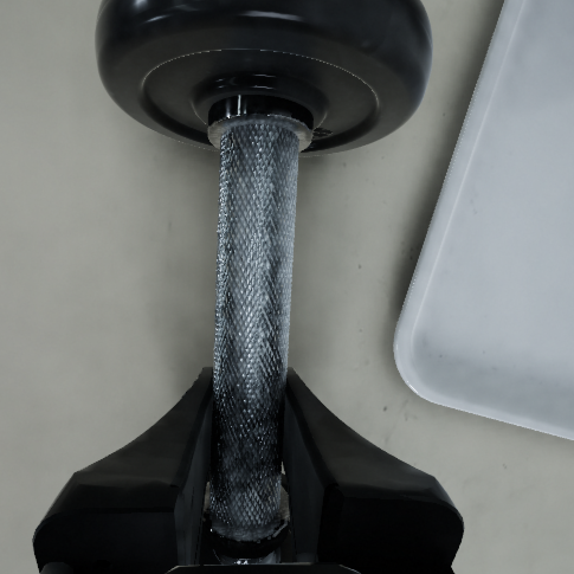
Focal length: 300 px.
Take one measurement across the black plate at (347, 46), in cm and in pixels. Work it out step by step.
Real span ~ 7.2 cm
Edges: (96, 26), (433, 50)
Span in pixels = sqrt((433 - 96)**2 + (50 - 26)**2) = 338 px
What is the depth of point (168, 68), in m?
0.076
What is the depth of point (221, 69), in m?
0.075
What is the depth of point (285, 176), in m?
0.089
